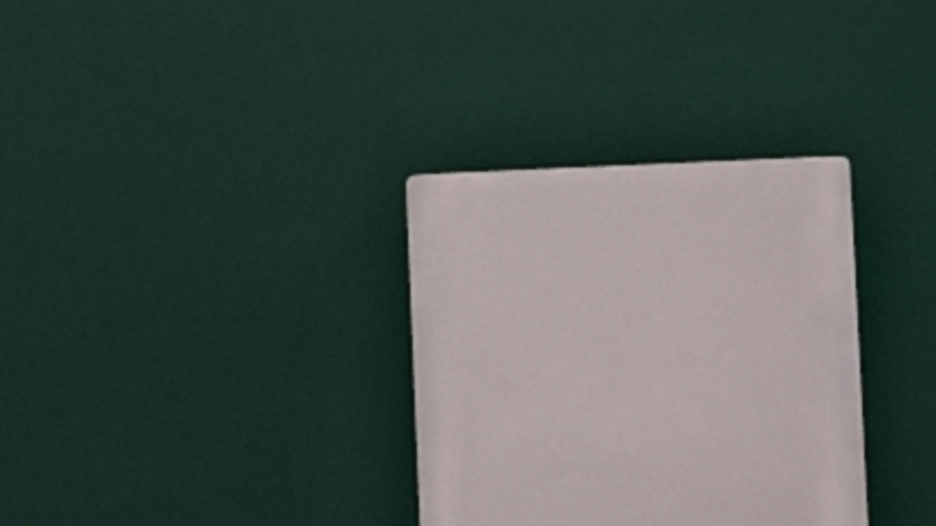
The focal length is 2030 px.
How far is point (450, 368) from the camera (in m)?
0.18
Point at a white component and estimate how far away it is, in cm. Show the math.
Pixel: (691, 516)
Opposite edges: (419, 477), (863, 458)
Size in pixels = sqrt((863 - 419)^2 + (477 - 458)^2) = 444 px
Physical size ≈ 3.9 cm
Depth = focal length * physical size / size in pixels = 2030 * 3.9 / 444 = 17.8 cm
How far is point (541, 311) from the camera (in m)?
0.18
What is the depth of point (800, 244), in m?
0.18
